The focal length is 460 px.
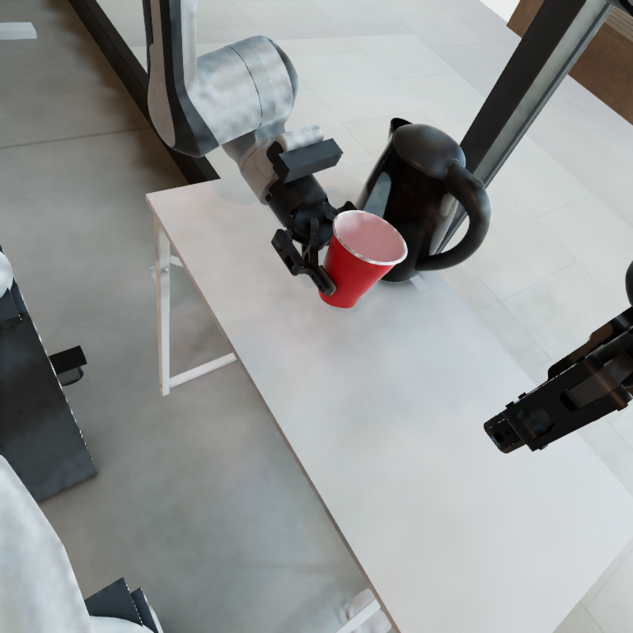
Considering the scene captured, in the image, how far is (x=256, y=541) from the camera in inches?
46.38

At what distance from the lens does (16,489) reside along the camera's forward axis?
17.1 cm

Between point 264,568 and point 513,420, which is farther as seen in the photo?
point 264,568

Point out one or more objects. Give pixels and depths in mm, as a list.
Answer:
- red cup (354, 269): 559 mm
- black kettle (404, 184): 643 mm

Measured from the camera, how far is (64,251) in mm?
1508

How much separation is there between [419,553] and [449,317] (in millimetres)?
370

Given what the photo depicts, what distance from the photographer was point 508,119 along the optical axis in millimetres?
686

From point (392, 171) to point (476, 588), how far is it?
1.768ft

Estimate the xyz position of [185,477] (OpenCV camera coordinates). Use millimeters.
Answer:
(-347, 426, 1218)

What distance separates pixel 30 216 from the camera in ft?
5.09

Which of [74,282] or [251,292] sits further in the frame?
[74,282]

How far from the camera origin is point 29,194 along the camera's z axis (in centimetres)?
159.9

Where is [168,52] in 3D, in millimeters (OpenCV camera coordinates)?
(-144, -257, 448)

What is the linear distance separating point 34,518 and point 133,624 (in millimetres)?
339

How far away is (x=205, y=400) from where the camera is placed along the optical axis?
1351mm

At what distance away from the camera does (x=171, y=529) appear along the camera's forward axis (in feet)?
3.75

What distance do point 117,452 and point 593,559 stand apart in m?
1.07

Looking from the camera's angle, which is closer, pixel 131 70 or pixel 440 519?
pixel 440 519
